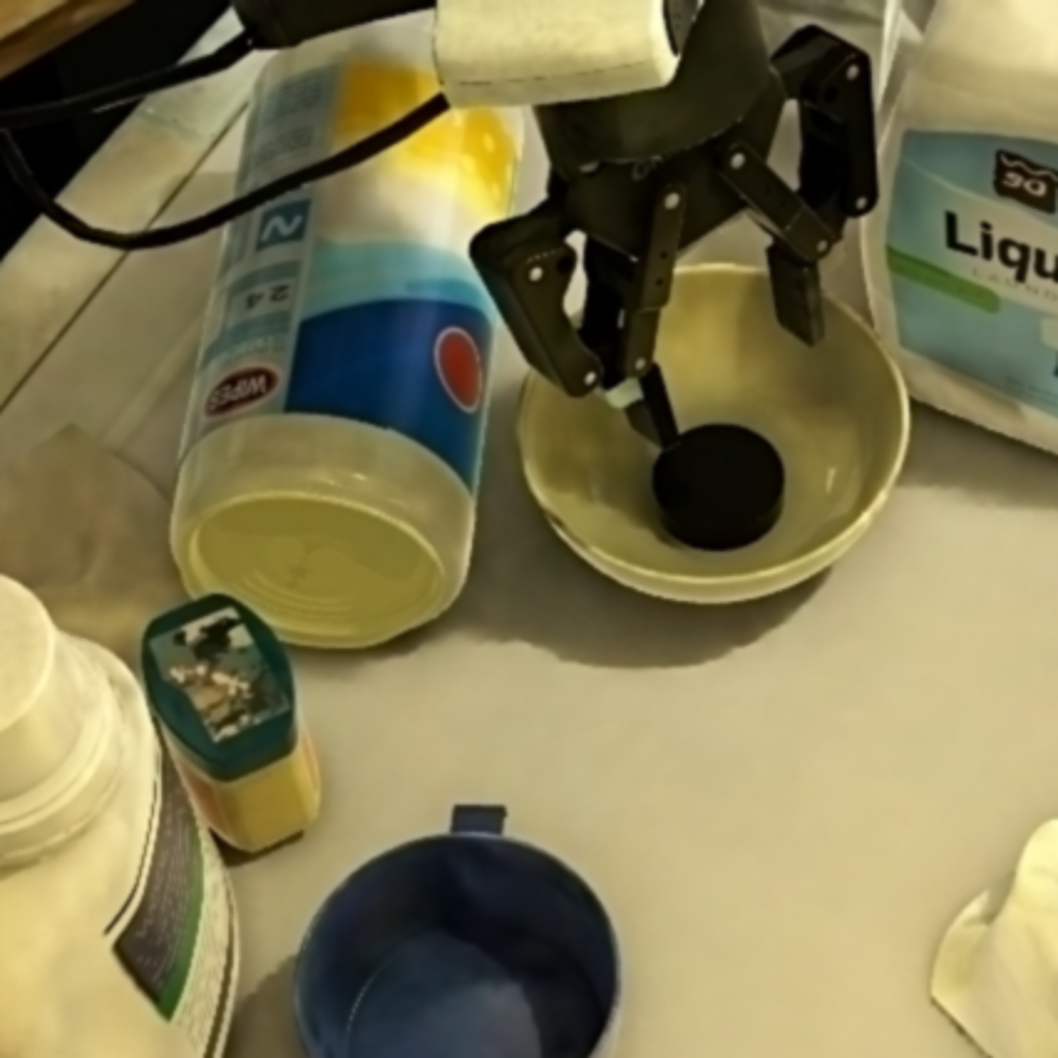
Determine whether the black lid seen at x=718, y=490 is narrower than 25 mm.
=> No.
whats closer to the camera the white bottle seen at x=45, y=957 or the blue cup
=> white bottle
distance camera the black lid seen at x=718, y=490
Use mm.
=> 980
